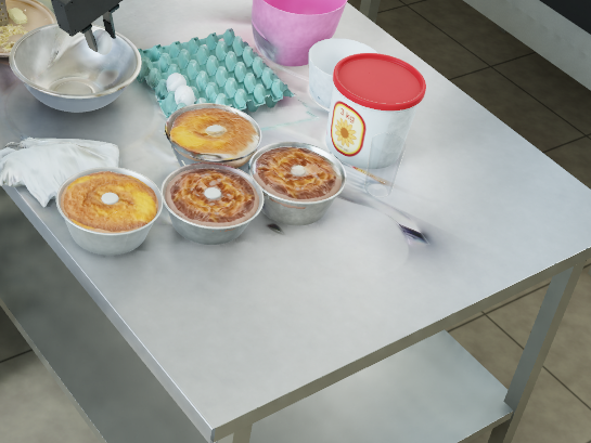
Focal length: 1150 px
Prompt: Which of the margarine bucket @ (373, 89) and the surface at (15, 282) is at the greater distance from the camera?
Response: surface at (15, 282)

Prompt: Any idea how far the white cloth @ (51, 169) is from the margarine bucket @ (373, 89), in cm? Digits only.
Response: 68

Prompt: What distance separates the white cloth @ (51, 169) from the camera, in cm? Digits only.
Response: 227

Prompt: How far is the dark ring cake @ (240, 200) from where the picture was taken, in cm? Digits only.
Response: 220

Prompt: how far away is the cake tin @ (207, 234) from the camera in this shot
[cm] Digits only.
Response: 217

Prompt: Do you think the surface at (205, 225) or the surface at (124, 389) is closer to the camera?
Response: surface at (205, 225)

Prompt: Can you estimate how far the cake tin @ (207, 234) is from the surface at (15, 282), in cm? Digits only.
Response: 94

